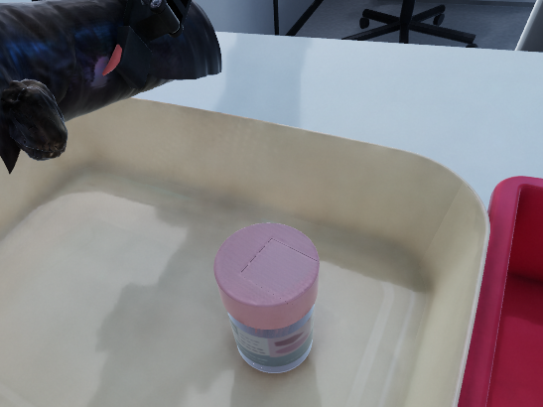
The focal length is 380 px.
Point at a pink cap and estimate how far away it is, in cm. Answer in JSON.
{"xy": [256, 276], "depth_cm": 17.4}
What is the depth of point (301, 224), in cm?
29.3
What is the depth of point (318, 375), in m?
0.223
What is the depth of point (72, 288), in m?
0.292
